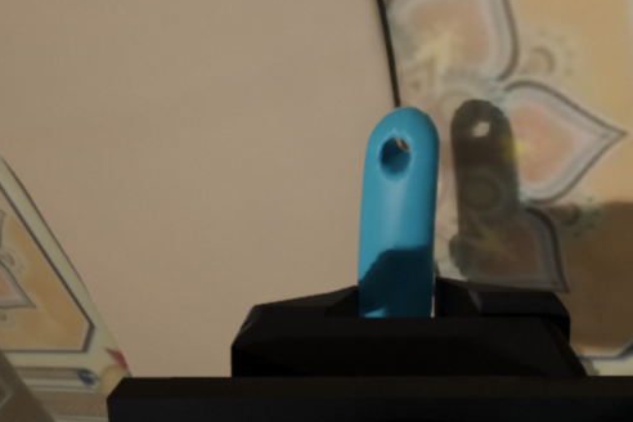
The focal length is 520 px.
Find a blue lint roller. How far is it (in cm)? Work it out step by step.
Pixel: (386, 270)
Opposite edges: (360, 209), (435, 213)
Apparent span = √((435 − 360)² + (213 − 209)²) = 75 px
True span ≈ 2.5 cm
Distance = focal length × true span / apparent span = 520 × 2.5 / 75 = 17.3 cm
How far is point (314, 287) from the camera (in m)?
0.294
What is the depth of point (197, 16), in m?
0.232
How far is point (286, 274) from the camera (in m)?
0.295
